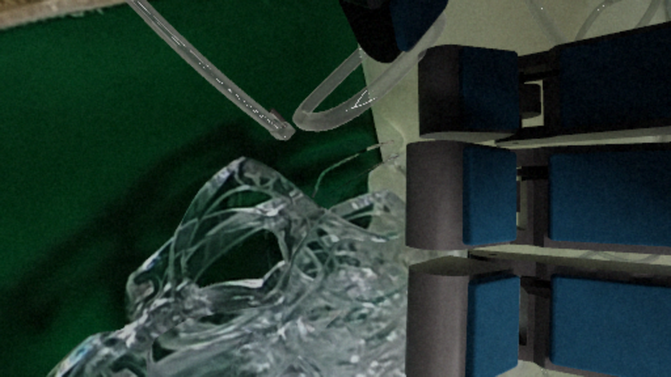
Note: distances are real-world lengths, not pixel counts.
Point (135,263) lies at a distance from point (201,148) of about 7 cm.
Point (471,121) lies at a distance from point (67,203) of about 17 cm.
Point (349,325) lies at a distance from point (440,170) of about 11 cm.
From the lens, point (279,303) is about 14 cm away.
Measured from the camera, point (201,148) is 17 cm away.
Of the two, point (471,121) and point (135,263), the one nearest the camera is point (471,121).
